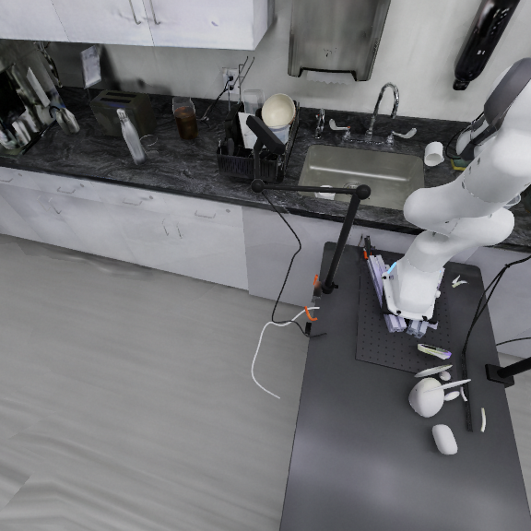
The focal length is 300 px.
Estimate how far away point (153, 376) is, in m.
1.742
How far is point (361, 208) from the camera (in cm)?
123.3
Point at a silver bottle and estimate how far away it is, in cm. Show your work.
Position in the image: (136, 147)
Edges: (121, 108), (140, 164)
Size in the image = √((140 − 121)² + (164 − 108)²) = 59 px
True size ≈ 26.0 cm
Depth = focal length × true size / size in the image = 300 × 26.0 / 59 = 132.2 cm
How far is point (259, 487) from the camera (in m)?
1.417
